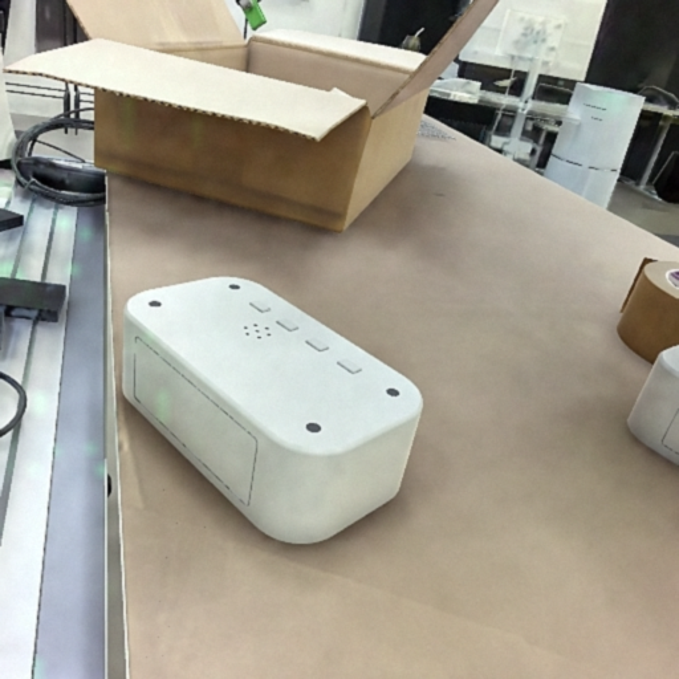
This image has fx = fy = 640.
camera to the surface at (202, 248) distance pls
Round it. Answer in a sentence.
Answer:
Looking through the camera, the surface at (202, 248) is about 0.47 m away.
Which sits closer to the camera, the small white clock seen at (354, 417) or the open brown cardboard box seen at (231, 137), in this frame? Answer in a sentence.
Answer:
Between the small white clock seen at (354, 417) and the open brown cardboard box seen at (231, 137), the lens is nearest to the small white clock.
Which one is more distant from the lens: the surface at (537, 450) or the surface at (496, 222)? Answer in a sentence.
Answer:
Of the two, the surface at (537, 450) and the surface at (496, 222), the farther is the surface at (496, 222).
